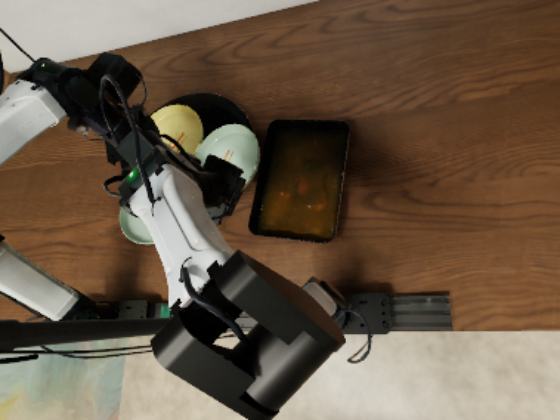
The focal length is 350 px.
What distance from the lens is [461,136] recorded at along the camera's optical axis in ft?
2.265

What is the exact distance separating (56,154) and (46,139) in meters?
0.074

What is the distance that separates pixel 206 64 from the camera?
0.957 metres

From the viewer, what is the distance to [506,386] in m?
1.156

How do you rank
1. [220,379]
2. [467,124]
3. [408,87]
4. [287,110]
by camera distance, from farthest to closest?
[287,110], [408,87], [467,124], [220,379]

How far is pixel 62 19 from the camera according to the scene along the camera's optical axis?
0.983 meters

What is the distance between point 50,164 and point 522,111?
1.186 metres

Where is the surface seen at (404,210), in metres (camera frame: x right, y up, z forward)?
(0.251, 0.000, 0.691)

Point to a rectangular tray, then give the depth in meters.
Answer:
(313, 148), 0.779 meters

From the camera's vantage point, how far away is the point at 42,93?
506 millimetres

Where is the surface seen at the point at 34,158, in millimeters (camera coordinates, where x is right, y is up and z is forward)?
(-703, 150, 1069)

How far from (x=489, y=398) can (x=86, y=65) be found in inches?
66.33

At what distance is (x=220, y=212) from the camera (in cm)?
58.2

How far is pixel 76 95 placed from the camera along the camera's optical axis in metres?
0.540

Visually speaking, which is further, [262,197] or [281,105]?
[281,105]

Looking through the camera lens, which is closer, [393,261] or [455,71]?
[393,261]

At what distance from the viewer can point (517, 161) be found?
645mm

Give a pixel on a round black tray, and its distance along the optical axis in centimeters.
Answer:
(225, 114), 89.0 centimeters

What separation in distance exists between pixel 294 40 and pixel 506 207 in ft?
2.049
